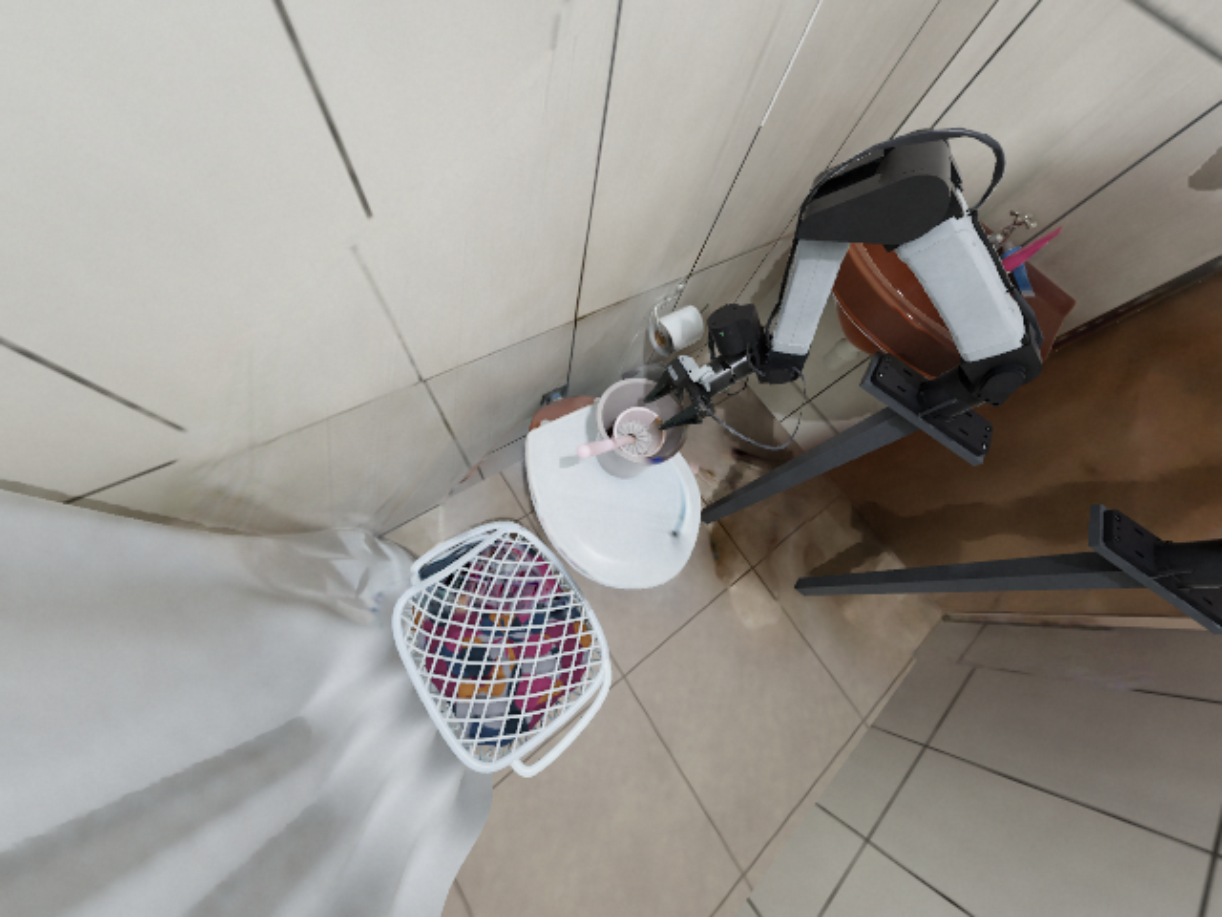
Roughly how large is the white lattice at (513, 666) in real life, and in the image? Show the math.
Real size ≈ 47.7 cm
Opposite edges: (440, 544), (564, 750)
Size in pixels = sqrt((564 - 440)^2 + (750 - 544)^2) = 240 px
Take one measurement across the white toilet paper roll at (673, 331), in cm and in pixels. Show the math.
Real size ≈ 13.6 cm
Opposite edges: (651, 342), (702, 317)
Size in pixels = sqrt((702 - 651)^2 + (342 - 317)^2) = 57 px
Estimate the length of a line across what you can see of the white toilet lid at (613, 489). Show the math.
Real size ≈ 43.8 cm
Opposite edges: (574, 411), (660, 583)
Size in pixels = sqrt((660 - 574)^2 + (583 - 411)^2) = 192 px
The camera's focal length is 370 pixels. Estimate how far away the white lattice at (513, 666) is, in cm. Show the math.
Depth = focal length * real size / size in pixels = 370 * 47.7 / 240 = 73.5 cm
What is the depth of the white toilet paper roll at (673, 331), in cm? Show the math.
Depth = focal length * real size / size in pixels = 370 * 13.6 / 57 = 88.3 cm
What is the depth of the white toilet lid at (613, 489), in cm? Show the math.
Depth = focal length * real size / size in pixels = 370 * 43.8 / 192 = 84.4 cm
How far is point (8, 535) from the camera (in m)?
0.346
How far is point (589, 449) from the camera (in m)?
0.506
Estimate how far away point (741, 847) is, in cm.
98.4
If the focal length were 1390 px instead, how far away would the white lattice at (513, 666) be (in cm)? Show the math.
Depth = focal length * real size / size in pixels = 1390 * 47.7 / 240 = 276.3 cm
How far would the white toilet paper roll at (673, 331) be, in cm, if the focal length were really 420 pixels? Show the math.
Depth = focal length * real size / size in pixels = 420 * 13.6 / 57 = 100.2 cm
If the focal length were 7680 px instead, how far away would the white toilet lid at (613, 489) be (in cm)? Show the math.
Depth = focal length * real size / size in pixels = 7680 * 43.8 / 192 = 1752.0 cm
